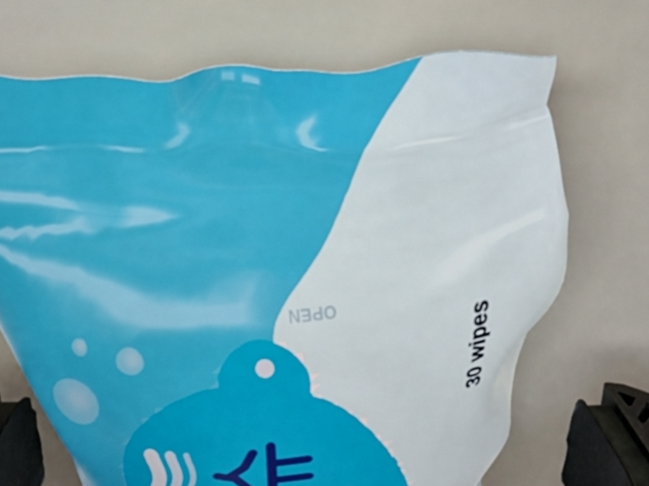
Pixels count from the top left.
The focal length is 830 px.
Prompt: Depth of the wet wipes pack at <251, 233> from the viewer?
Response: 10.9 cm

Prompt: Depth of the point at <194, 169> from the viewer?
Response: 11.1 cm

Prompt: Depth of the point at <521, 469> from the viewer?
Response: 20.5 cm

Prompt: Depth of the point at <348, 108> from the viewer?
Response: 11.1 cm

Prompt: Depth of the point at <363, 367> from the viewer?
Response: 11.0 cm

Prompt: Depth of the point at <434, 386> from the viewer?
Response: 11.4 cm

